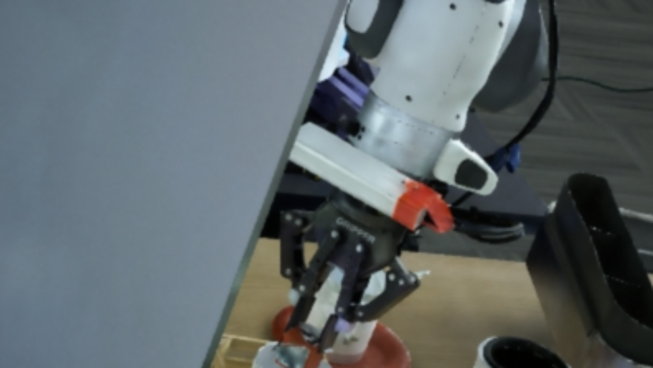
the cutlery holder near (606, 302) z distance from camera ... 9.4 feet
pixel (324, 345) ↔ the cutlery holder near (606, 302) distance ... 1.0 feet
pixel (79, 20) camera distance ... 8.4 feet
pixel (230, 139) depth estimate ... 7.4 feet
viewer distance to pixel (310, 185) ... 10.9 feet
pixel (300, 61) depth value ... 7.1 feet
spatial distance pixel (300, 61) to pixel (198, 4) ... 0.6 feet
